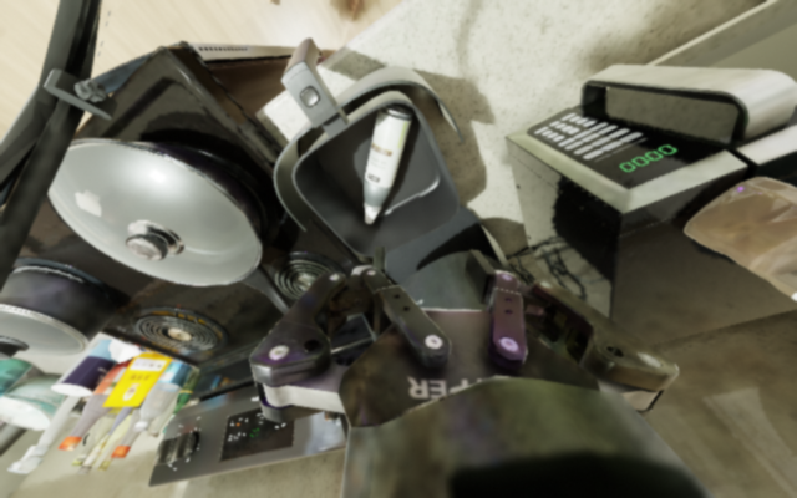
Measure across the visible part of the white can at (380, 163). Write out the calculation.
Real span ≈ 20.6 cm
Edges: (364, 219), (397, 106)
Apparent span = sqrt((397 - 364)^2 + (219 - 106)^2) = 118 px
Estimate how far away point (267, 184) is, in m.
0.407
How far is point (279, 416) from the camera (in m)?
0.078
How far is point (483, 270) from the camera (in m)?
0.140
